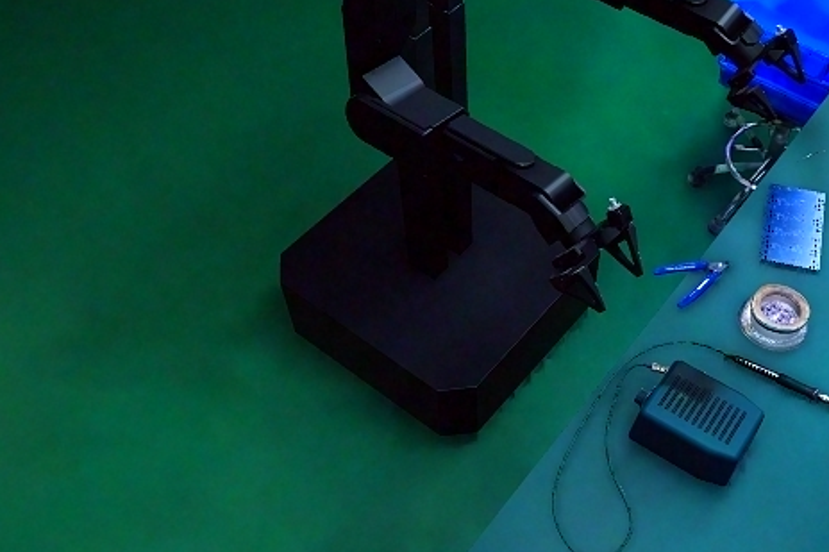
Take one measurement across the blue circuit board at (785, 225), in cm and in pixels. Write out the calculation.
True span ≈ 10.3 cm
Opposite edges: (764, 223), (821, 230)
Span in the image = √((821 − 764)² + (230 − 223)²) = 57 px
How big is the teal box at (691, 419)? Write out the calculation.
True span ≈ 18.3 cm
Opposite edges: (638, 391), (746, 450)
Span in the image = √((746 − 638)² + (450 − 391)²) = 123 px
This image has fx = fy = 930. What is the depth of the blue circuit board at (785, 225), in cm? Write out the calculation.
Distance = focal length × true span / span in the image = 930 × 10.3 / 57 = 168.1 cm
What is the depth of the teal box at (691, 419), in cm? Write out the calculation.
Distance = focal length × true span / span in the image = 930 × 18.3 / 123 = 138.4 cm
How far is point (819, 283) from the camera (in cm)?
162.9
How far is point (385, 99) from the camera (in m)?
1.418
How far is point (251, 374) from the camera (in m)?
2.335
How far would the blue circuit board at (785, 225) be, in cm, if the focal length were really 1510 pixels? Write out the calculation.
Distance = focal length × true span / span in the image = 1510 × 10.3 / 57 = 272.9 cm
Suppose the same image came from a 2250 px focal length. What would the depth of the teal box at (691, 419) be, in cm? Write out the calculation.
Distance = focal length × true span / span in the image = 2250 × 18.3 / 123 = 334.8 cm
